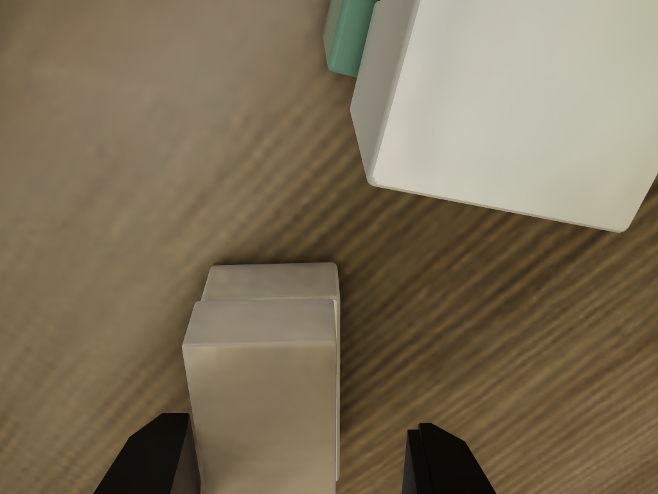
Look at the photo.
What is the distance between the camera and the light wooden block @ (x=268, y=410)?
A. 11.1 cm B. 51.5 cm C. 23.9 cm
A
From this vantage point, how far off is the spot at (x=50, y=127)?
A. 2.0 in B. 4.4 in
B
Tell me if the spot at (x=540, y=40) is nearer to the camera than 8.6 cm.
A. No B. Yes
B
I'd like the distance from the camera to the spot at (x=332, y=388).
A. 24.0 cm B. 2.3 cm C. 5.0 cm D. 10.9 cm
D
